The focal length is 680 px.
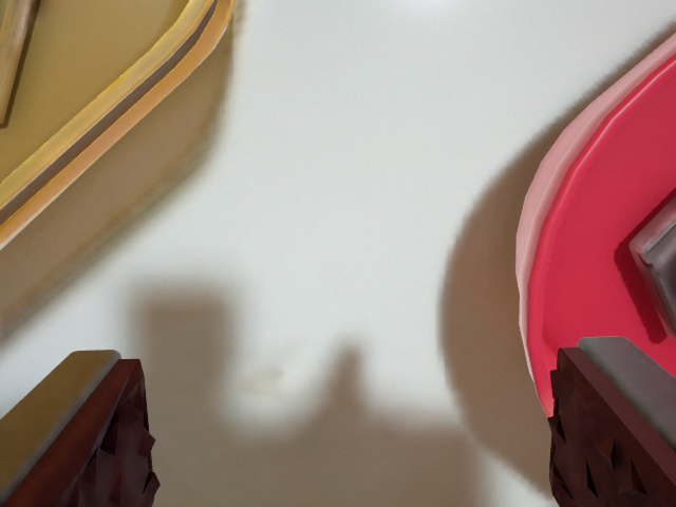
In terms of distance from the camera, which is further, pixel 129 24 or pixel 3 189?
pixel 129 24

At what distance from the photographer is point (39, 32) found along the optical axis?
0.163 metres

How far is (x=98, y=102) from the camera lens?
10.4cm

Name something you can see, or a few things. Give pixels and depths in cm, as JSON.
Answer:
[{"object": "yellow tub", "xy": [82, 161], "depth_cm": 13.1}]

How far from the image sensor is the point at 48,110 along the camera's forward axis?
16.7cm

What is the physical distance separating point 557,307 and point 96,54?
0.481 ft

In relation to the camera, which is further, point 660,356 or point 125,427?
point 660,356

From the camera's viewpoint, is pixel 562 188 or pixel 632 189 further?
pixel 632 189

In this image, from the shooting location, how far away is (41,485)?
0.048m

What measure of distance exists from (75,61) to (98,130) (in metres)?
0.022

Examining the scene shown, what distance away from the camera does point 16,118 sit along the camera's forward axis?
0.167m

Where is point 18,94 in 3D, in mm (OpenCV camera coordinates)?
(-78, -39, 166)

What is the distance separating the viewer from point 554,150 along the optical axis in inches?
7.19

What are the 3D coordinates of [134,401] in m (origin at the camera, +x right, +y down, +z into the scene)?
(-0.020, 0.015, 0.067)

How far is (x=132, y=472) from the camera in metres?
0.066

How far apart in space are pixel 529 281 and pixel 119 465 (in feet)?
0.325

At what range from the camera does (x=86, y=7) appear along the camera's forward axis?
0.534ft

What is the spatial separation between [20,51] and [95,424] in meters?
0.131
